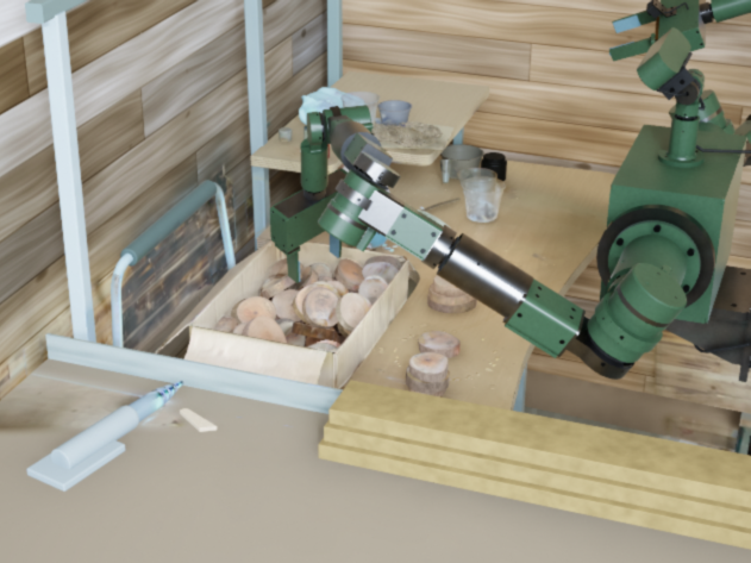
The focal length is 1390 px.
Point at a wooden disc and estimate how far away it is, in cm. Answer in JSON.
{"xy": [424, 368], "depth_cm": 221.0}
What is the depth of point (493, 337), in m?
2.406
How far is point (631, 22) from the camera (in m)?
2.545
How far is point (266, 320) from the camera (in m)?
2.359
